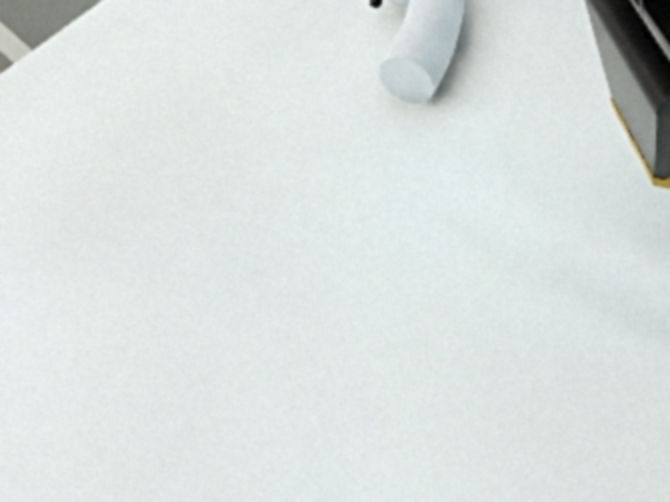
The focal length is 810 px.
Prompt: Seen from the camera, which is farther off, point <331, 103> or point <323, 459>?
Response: Point <331, 103>.

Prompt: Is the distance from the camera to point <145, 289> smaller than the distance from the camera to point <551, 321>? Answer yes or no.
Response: No.

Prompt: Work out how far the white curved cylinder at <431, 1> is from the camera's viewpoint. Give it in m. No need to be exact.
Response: 0.39 m.

